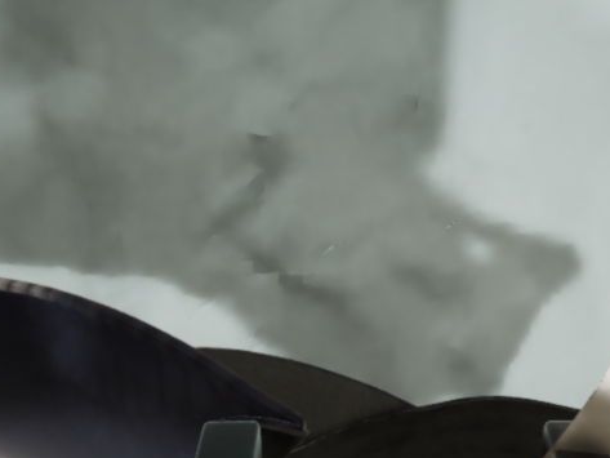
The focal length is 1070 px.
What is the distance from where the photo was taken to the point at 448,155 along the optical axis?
40.2cm

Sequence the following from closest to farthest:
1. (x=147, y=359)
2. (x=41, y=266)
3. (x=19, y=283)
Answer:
(x=147, y=359)
(x=19, y=283)
(x=41, y=266)

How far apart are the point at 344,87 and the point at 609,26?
0.096m

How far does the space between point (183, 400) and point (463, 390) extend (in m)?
0.267

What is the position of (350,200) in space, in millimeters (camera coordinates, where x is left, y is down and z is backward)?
(-17, -11, -397)

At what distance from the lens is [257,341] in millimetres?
424

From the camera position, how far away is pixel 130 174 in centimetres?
39.8

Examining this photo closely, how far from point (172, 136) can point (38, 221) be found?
65mm

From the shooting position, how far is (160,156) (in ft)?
1.294

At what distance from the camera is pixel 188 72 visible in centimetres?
38.3

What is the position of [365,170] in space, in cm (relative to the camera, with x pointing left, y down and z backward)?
(-2.2, -2.2, -39.7)

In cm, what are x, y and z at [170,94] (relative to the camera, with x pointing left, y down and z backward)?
(4.8, -4.8, -38.5)

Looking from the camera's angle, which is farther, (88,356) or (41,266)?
(41,266)

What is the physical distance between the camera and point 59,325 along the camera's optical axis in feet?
0.684

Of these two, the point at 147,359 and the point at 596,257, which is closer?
the point at 147,359

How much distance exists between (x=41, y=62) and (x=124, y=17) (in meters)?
0.035

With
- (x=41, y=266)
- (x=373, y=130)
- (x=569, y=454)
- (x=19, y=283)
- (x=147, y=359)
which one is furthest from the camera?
(x=41, y=266)

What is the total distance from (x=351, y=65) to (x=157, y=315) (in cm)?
12.7

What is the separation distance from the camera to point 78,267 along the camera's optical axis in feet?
1.365

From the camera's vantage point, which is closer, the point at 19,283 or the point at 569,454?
the point at 569,454

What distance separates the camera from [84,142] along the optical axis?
38.7 cm

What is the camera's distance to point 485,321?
1.398ft

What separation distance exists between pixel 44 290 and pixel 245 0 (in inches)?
7.75
